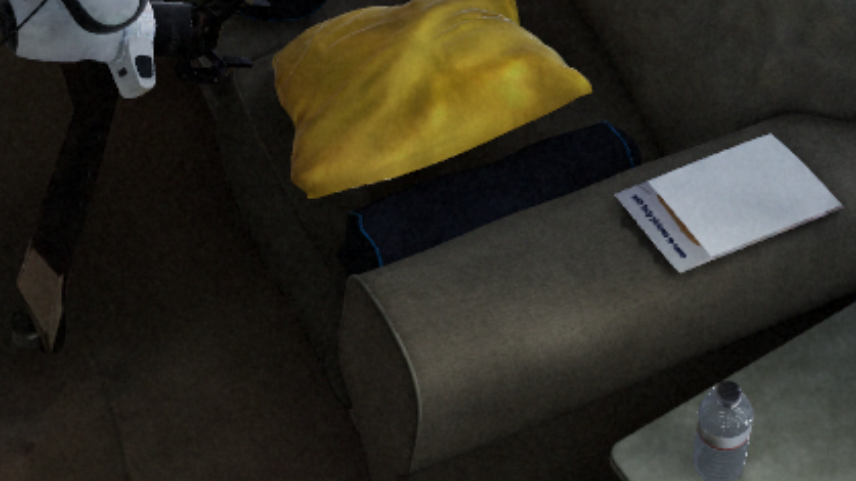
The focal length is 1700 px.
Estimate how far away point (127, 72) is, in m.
2.183
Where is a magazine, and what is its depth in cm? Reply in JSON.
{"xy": [758, 170], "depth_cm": 210.9}
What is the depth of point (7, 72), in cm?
320.6
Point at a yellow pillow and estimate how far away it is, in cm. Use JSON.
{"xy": [459, 86], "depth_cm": 225.9}
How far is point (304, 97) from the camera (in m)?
2.346
